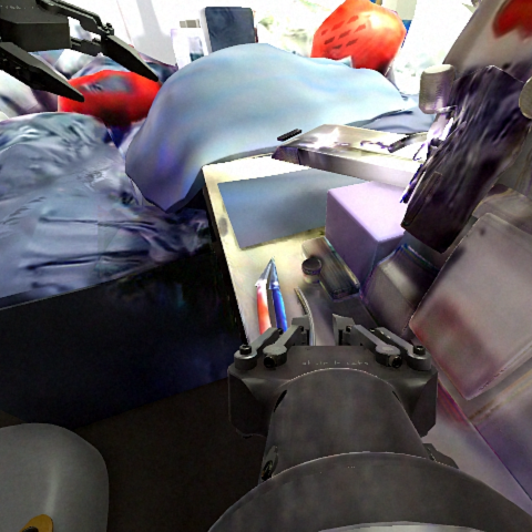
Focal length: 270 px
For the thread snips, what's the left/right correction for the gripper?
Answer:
0.042 m left
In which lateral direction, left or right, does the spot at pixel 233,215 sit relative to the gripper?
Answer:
Left
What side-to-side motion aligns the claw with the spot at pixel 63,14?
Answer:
0.257 m left
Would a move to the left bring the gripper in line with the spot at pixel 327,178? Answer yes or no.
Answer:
No
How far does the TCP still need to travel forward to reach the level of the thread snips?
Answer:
0.041 m
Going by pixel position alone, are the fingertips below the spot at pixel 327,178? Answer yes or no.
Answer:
Yes
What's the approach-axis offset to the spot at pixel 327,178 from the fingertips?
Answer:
0.277 m
